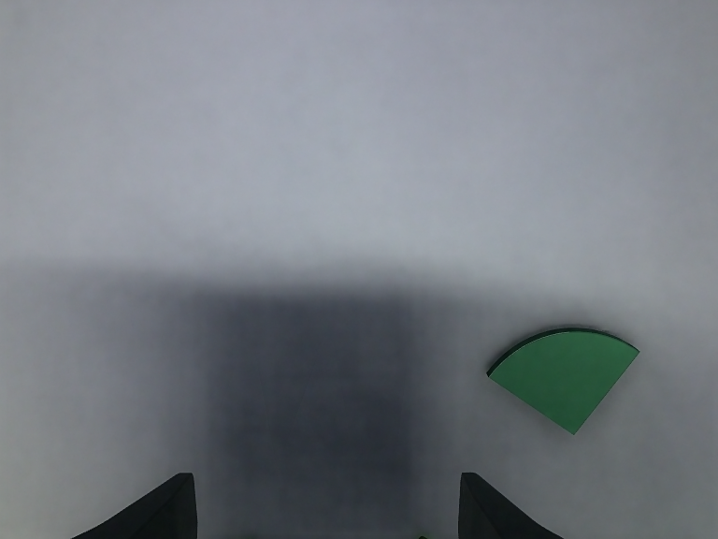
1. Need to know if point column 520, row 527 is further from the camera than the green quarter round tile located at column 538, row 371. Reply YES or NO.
NO
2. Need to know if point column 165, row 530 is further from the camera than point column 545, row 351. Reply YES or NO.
NO
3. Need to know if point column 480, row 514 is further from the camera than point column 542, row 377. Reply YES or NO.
NO
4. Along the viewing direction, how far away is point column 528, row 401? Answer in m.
~0.198 m
